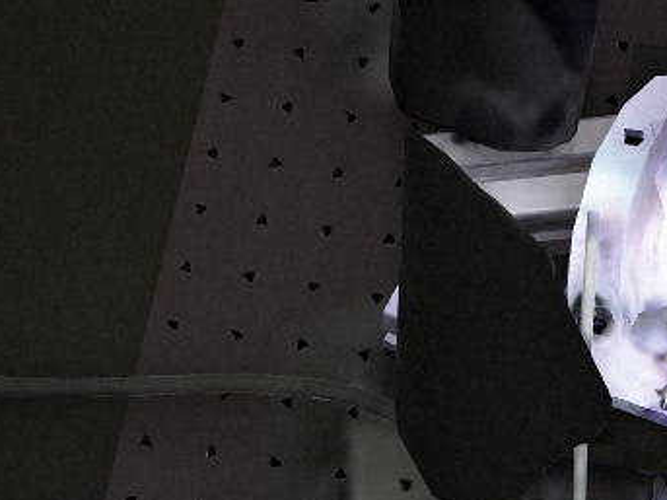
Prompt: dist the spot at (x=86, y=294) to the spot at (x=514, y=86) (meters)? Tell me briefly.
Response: Estimated: 0.19 m.

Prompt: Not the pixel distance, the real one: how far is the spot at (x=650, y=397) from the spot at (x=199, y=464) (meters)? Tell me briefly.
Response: Best guess: 0.18 m.

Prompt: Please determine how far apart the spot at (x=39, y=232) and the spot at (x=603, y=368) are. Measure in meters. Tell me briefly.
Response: About 0.25 m apart.

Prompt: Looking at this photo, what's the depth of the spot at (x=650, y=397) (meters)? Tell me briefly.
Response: Somewhere near 1.67 m.

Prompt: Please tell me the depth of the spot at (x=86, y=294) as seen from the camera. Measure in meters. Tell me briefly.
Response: About 1.78 m from the camera.

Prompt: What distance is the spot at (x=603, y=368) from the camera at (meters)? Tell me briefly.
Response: Approximately 1.68 m.

